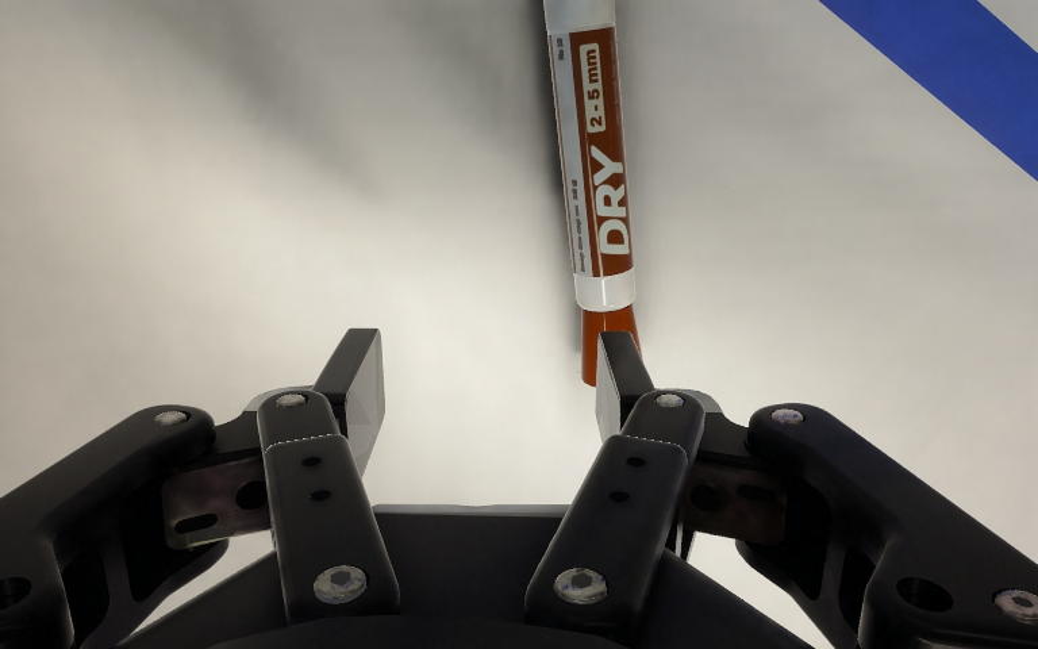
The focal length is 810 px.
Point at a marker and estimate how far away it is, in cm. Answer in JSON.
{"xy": [594, 112], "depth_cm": 20.7}
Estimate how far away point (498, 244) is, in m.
0.24
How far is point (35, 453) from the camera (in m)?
0.27
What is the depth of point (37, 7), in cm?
21.5
